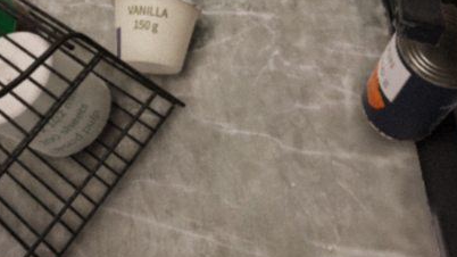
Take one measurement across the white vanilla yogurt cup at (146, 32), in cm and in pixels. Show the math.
True size ≈ 7.4 cm
Edges: (116, 32), (191, 32)
Size in the image = 191 - 116 = 75 px
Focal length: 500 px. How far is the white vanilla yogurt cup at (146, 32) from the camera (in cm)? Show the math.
Distance from the camera = focal length · true size / size in the image = 500 · 7.4 / 75 = 49.3 cm
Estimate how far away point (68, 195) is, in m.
0.514
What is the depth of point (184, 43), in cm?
51.9
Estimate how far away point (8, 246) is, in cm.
50.5
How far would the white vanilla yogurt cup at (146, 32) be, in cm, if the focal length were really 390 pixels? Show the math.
Distance from the camera = focal length · true size / size in the image = 390 · 7.4 / 75 = 38.5 cm
